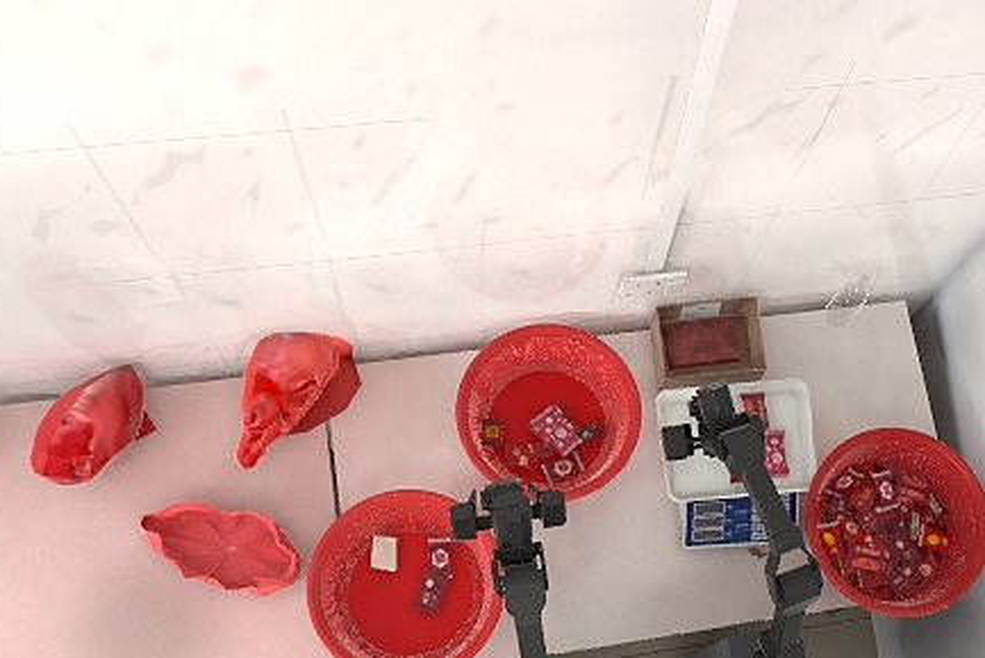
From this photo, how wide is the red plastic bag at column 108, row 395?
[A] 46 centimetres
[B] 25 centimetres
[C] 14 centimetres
[C]
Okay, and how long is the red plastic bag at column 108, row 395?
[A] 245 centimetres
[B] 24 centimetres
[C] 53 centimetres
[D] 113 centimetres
[B]
